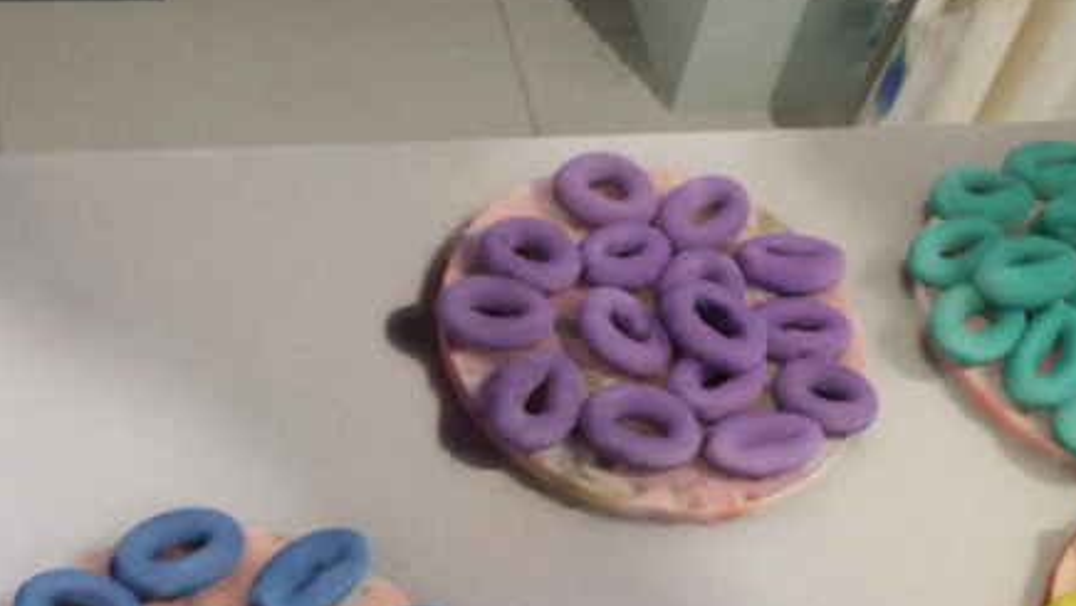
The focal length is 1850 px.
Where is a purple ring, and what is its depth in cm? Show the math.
Position in the image: (520, 228)
Endpoints: (480, 235), (580, 271)
Apparent size = √((580 − 480)² + (271 − 235)²) = 106 px
Actual size ≈ 2.5 cm
Depth = focal length × actual size ÷ apparent size = 1850 × 2.5 ÷ 106 = 43.6 cm
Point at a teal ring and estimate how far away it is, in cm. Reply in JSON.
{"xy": [1030, 162], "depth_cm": 47.4}
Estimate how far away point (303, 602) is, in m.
0.360
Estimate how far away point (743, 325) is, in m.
0.413
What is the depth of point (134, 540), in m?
0.361
